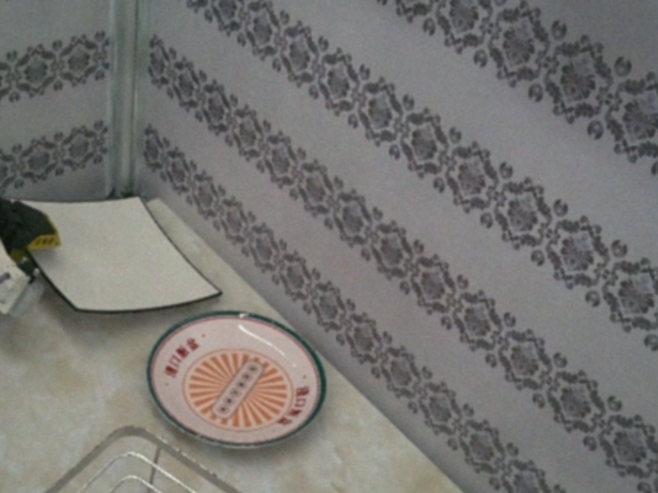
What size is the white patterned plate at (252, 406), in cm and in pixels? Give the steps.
Real size ≈ 20.0 cm
Opposite edges: (147, 380), (326, 380)
Size in the image = 326 - 147 = 179 px
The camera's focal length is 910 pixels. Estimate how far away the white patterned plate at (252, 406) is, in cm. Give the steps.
Depth = focal length × real size / size in the image = 910 × 20.0 / 179 = 101.7 cm
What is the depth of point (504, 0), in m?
0.73
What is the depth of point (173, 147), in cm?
119.6
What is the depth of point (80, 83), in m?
1.16
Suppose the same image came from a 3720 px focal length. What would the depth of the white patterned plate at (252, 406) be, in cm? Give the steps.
Depth = focal length × real size / size in the image = 3720 × 20.0 / 179 = 415.6 cm
